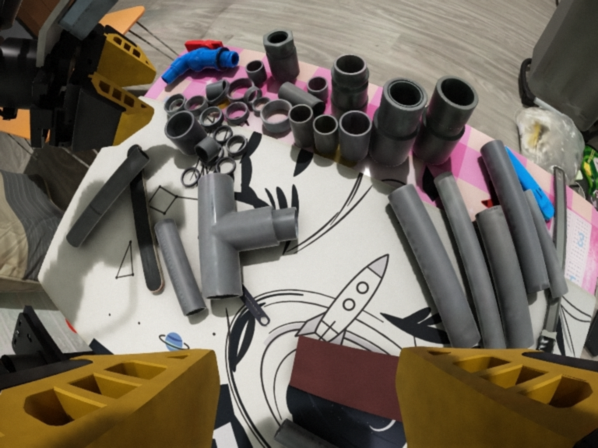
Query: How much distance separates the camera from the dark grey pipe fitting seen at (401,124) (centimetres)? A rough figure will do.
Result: 20 centimetres, roughly.
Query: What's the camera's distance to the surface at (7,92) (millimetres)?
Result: 114 millimetres, roughly.
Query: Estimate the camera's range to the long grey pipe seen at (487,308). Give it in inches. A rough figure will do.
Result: 8 inches.
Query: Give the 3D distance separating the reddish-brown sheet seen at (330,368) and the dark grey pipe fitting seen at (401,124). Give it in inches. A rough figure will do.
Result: Roughly 8 inches.
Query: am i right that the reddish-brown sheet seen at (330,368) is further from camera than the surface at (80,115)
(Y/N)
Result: Y
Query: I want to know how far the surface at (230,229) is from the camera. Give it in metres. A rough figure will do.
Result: Looks like 0.22 metres.
